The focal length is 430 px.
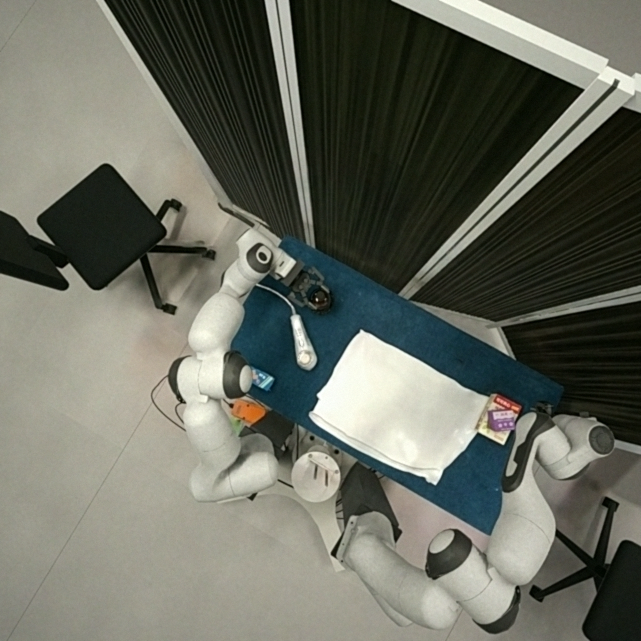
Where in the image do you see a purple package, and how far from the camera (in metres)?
(504, 421), 1.474 metres

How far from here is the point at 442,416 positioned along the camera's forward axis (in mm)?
1558

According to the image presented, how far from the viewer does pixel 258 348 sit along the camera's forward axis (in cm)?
160.7

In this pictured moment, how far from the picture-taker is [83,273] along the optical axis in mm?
1858

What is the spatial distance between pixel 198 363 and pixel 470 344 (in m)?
1.009

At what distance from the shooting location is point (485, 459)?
5.075 ft

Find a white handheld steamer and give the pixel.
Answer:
[300,340]

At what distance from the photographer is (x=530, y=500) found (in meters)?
0.946

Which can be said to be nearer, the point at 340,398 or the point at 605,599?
the point at 340,398

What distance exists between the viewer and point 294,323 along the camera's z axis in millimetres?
1522

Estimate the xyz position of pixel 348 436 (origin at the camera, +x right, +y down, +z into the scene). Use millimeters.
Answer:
(103, 423, 1561)

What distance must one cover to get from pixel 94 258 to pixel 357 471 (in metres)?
1.514

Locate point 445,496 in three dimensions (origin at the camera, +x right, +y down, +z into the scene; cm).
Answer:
(44.8, 62.9, 153.6)

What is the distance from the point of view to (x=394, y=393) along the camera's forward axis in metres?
1.570

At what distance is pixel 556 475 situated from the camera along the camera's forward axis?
1076 mm

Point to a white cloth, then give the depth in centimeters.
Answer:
(424, 403), 156.5 centimeters

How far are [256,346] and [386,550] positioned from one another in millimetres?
808

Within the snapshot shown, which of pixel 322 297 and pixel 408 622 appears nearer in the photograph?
pixel 408 622

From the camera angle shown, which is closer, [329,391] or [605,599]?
[329,391]

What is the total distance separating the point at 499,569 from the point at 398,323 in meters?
0.885
